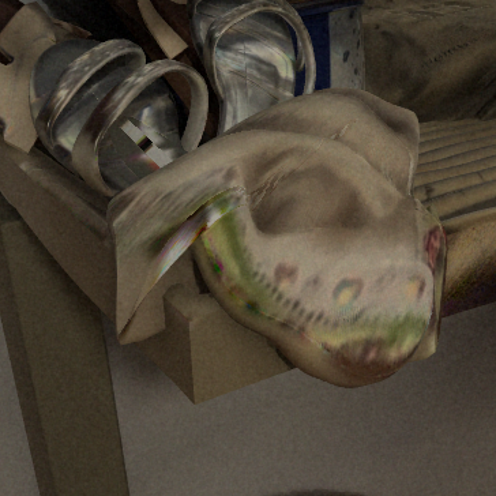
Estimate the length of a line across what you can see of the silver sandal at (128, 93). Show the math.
Physical size ≈ 10.1 cm
Opposite edges: (43, 145), (180, 62)
Apparent size = √((180 - 43)² + (145 - 62)²) = 160 px
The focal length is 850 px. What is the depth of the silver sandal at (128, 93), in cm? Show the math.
Distance from the camera = focal length × physical size / apparent size = 850 × 10.1 / 160 = 53.7 cm
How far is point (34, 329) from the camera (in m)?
0.783
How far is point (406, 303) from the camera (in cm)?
35.9
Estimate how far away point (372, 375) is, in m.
0.353
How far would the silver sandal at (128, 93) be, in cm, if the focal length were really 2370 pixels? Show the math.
Distance from the camera = focal length × physical size / apparent size = 2370 × 10.1 / 160 = 149.6 cm
